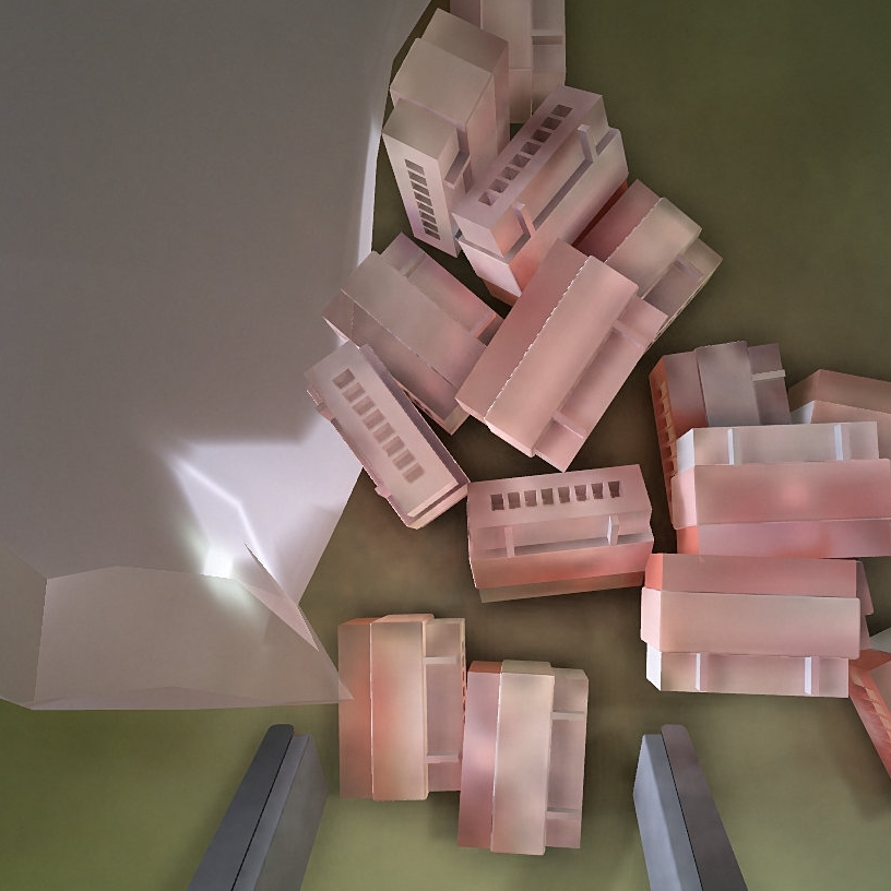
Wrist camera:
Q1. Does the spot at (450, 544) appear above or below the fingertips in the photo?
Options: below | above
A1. above

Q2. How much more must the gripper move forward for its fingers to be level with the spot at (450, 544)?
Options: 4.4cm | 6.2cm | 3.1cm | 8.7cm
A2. 3.1cm

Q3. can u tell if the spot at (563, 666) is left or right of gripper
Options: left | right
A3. right

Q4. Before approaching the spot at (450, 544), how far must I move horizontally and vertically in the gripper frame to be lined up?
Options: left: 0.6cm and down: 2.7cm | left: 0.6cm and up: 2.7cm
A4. left: 0.6cm and up: 2.7cm

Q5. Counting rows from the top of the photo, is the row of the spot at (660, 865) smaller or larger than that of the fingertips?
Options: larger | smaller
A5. larger

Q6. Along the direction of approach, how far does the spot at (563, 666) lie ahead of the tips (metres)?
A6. 0.017m

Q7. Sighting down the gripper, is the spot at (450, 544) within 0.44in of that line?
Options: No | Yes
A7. No

